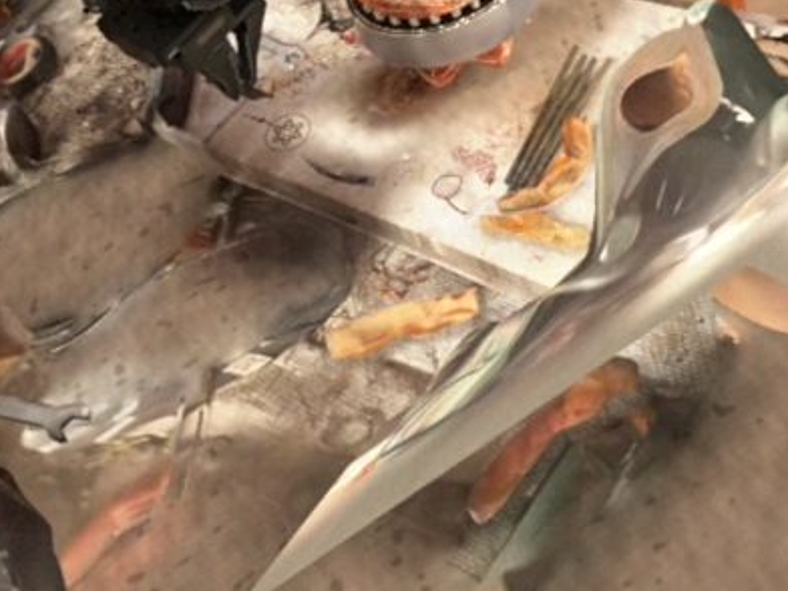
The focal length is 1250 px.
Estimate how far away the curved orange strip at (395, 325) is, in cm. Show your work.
Actual size ≈ 9.2 cm
Endpoints: (327, 349), (475, 298)
Size in pixels = √((475 - 327)² + (349 - 298)²) = 157 px
Depth = focal length · actual size / size in pixels = 1250 · 9.2 / 157 = 73.2 cm
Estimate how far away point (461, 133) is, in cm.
81.4
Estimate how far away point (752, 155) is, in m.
0.488
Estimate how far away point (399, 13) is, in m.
0.808
